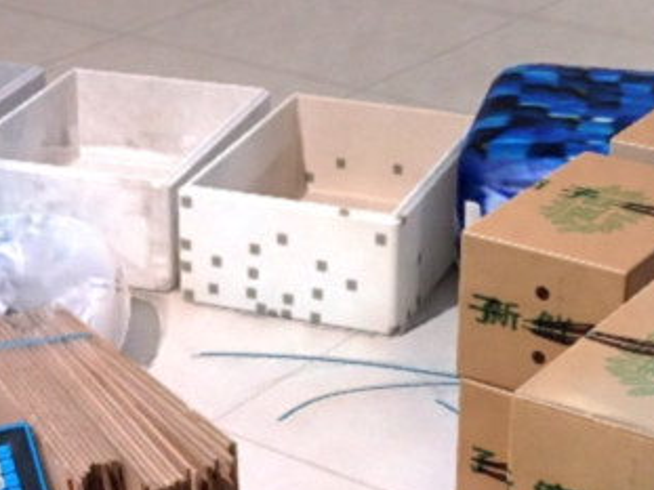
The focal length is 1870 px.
What's the camera's distance to the spot at pixel x=520, y=158 (m)?
Answer:
3.46 meters
What's the camera's distance to the spot at pixel x=202, y=314 (m)?
Answer:
3.55 meters
What's the camera's distance to the spot at pixel x=354, y=310 (m)?
Answer:
3.47 meters
What's the camera's distance to the spot at pixel x=360, y=451 (m)?
Answer:
3.08 meters
What's the camera's distance to the spot at pixel x=644, y=219 (m)?
Answer:
2.10 meters
What's the camera's distance to the spot at pixel x=230, y=392 (m)?
Answer:
3.26 meters
Work out how far the spot at pixel x=74, y=236 is from the camera's viewpoint. Measure in m.
Answer:
3.27 meters
Distance of the spot at pixel x=520, y=158 relative to the spot at pixel x=202, y=314 (m)?
Answer:
0.66 meters
